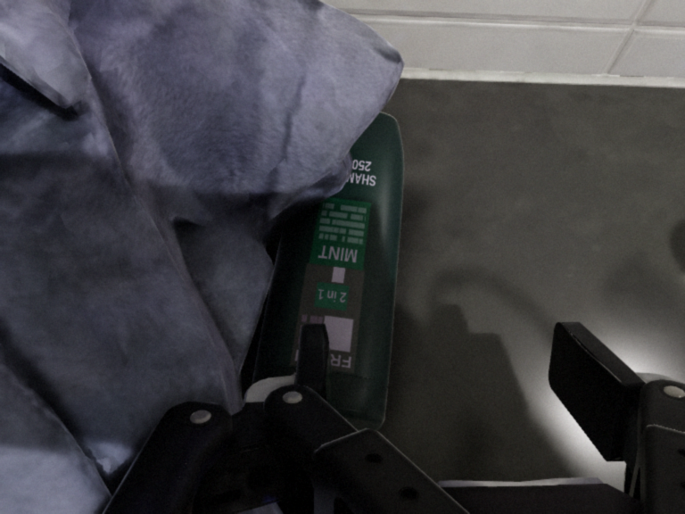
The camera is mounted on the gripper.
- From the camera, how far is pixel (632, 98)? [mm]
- 288mm.
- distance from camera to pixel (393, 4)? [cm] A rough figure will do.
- 25cm.
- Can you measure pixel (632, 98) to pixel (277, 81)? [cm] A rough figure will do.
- 22cm.
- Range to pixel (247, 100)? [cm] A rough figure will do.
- 16cm.
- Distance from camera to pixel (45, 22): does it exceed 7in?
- No.
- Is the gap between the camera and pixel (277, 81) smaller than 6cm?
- No.
